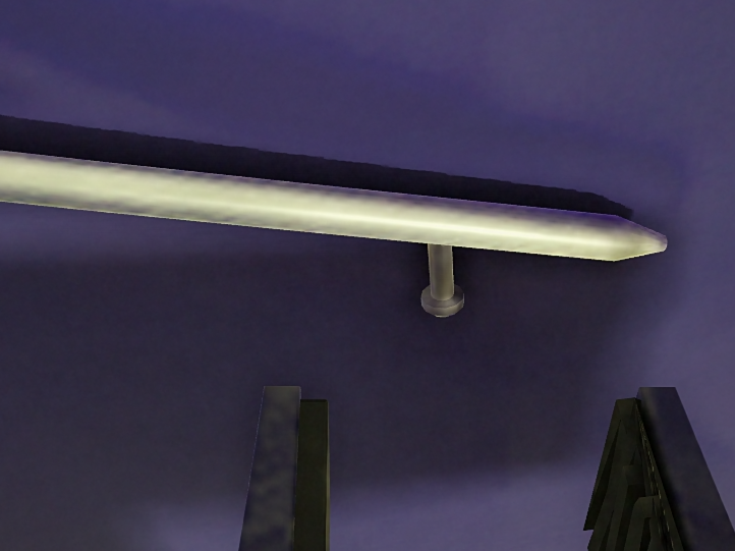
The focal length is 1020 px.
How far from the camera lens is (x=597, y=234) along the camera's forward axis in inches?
4.33

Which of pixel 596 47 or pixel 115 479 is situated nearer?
pixel 596 47

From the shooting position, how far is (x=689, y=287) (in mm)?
128

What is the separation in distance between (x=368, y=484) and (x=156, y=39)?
0.255 feet

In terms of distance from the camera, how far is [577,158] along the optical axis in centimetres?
11.3

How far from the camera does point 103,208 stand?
9.9 cm

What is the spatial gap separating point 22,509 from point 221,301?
0.052 meters

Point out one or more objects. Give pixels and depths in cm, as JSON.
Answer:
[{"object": "screw", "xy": [451, 298], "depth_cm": 12.0}]

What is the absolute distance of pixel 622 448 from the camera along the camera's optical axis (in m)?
0.107

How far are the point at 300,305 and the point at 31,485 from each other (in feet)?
0.170

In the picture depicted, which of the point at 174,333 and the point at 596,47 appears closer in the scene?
the point at 596,47

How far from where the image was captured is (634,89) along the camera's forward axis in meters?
0.107

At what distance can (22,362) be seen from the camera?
127 mm

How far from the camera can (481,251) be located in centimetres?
12.1

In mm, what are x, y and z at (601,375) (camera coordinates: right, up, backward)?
(32, -13, -138)

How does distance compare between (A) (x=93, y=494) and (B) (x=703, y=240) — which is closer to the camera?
(B) (x=703, y=240)

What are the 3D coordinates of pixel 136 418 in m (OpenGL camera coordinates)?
(-0.031, -0.019, -0.136)

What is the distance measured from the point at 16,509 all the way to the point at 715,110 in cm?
11.0
